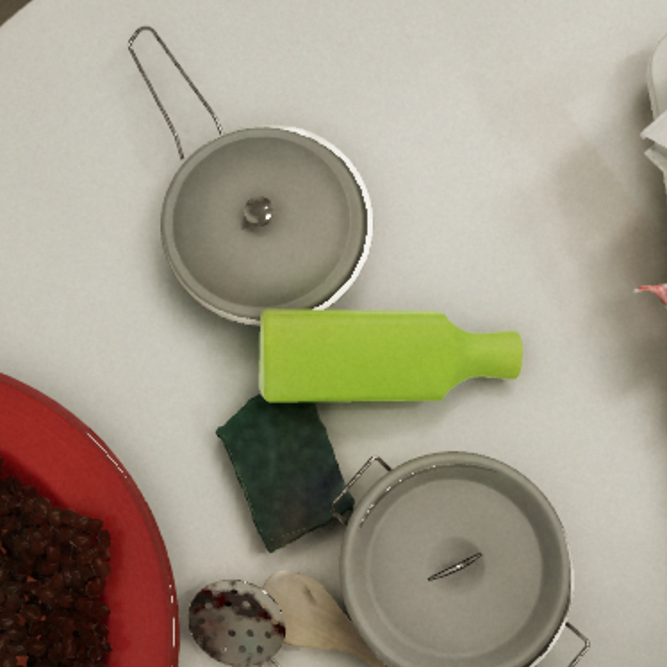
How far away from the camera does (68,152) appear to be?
50.9 centimetres

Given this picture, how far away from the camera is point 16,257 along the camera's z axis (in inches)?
19.57

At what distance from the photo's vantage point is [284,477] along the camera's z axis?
0.453 m

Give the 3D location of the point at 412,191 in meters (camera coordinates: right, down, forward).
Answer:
(0.040, -0.070, 0.499)

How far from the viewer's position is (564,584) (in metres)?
0.416

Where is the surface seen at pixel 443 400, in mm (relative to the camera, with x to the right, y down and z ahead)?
(53, 32, 475)

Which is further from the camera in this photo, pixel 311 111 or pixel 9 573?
pixel 311 111

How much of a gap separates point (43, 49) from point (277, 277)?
0.182m

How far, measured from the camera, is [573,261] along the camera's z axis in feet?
1.604

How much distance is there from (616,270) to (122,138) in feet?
0.834

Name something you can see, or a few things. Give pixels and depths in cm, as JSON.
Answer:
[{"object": "green bottle", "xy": [330, 346], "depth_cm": 43.9}]

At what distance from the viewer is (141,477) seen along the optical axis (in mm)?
471

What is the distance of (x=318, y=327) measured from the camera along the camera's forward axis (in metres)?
0.437

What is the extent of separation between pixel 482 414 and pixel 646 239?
0.120 meters

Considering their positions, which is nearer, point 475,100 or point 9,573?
point 9,573

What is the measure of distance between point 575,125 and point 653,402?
14.4 cm

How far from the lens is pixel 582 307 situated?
19.04 inches
